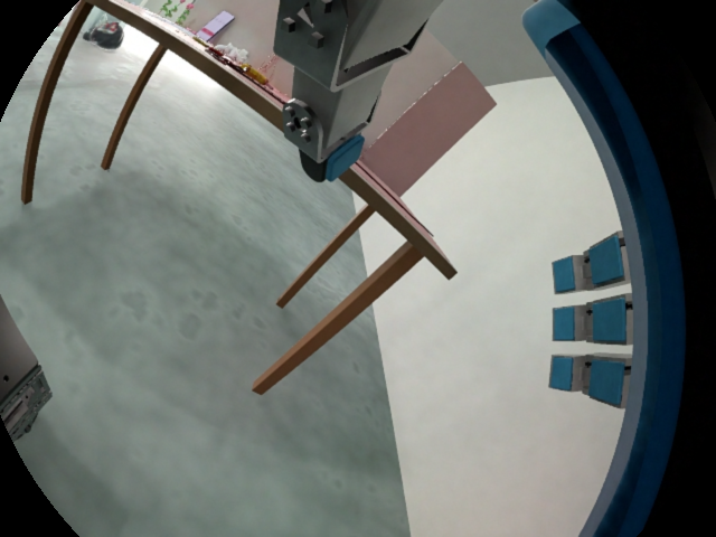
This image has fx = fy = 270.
distance camera to pixel [536, 412] (m) ... 0.694
closer one (pixel [415, 410], pixel [559, 492]) ... pixel [559, 492]
pixel [479, 379] depth value (m) ... 0.975
pixel [401, 226] distance to camera (m) ... 0.485
range to pixel [585, 101] (m) ... 0.019
pixel [515, 220] distance from lens (m) ... 1.336
pixel [479, 379]–pixel [401, 226] distance (m) ... 0.851
pixel [536, 412]–pixel [559, 492] distance (m) ... 0.318
